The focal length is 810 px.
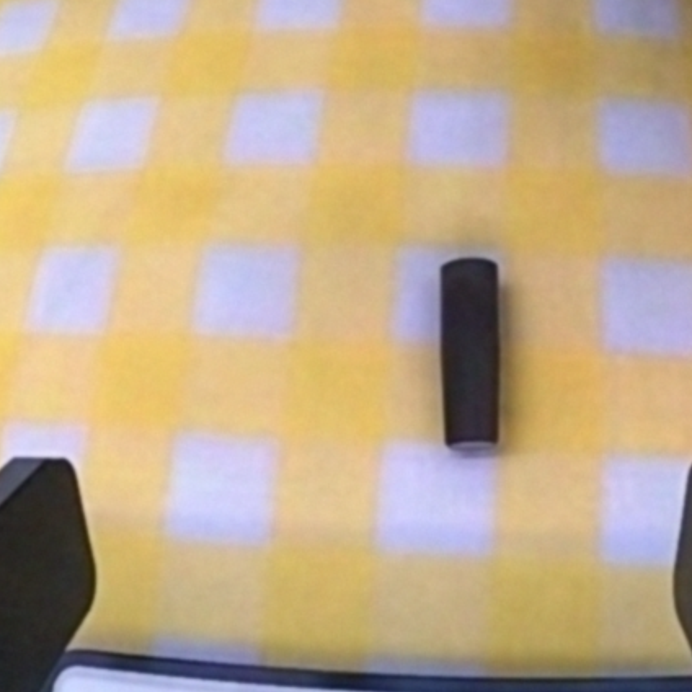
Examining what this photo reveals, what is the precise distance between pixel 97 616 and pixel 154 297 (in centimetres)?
8.9

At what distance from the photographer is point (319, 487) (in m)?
0.202

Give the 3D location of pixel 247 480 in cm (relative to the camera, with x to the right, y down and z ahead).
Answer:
(-2.6, 3.4, 20.6)

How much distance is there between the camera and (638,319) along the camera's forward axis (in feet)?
0.669

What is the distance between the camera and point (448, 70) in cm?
24.0

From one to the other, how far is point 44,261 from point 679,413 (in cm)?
18.9

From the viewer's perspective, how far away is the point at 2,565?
80 mm

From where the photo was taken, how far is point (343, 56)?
248 mm

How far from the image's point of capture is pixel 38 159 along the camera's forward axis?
254 mm

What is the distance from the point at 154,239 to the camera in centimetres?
23.5

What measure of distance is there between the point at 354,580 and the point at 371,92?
5.66 inches

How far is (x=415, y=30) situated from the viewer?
248 mm

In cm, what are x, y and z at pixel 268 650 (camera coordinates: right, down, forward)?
(-2.0, 7.5, 19.0)

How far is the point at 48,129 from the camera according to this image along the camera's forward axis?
258 mm

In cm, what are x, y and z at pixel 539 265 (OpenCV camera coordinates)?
(5.2, -2.2, 21.3)
